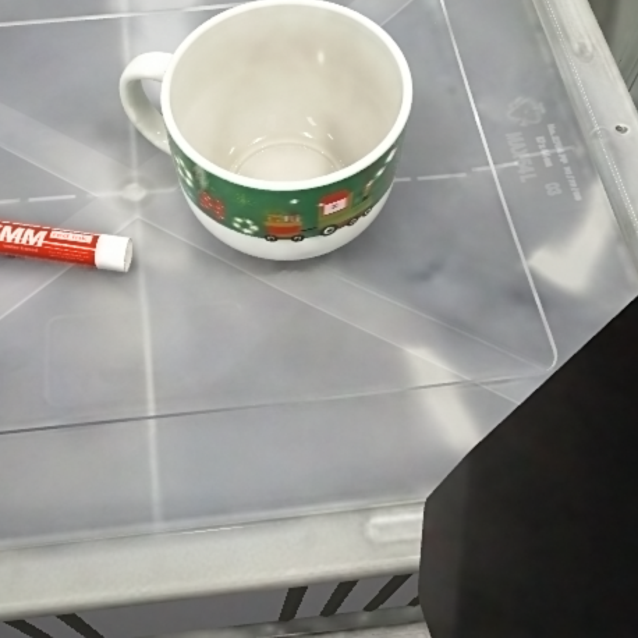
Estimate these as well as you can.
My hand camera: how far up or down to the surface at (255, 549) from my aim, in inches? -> The vertical component of the surface at (255, 549)'s offset from the gripper axis, in the wrist image, is 6.7 in down.
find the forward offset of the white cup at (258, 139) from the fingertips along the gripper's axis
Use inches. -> Counting only the direction the gripper points, the white cup at (258, 139) is ahead of the jaw tips by 17.3 in.
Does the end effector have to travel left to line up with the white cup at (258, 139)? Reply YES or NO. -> NO
